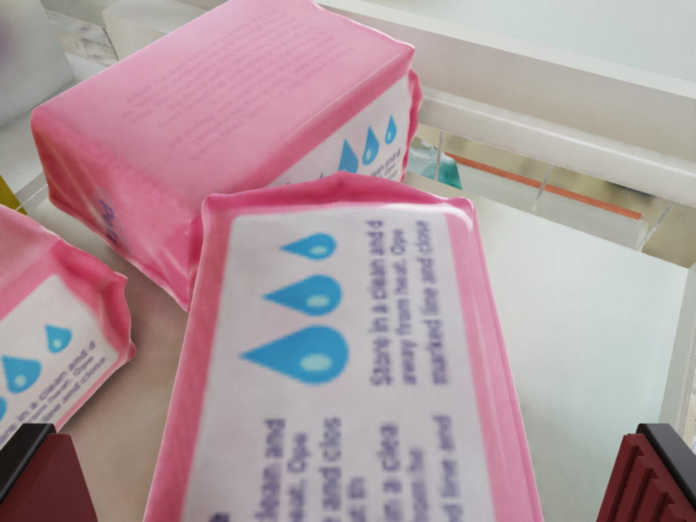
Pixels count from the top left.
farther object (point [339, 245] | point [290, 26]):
point [290, 26]
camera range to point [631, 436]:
8.1 centimetres
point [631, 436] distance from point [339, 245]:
7.7 centimetres
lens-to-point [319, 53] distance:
22.1 centimetres
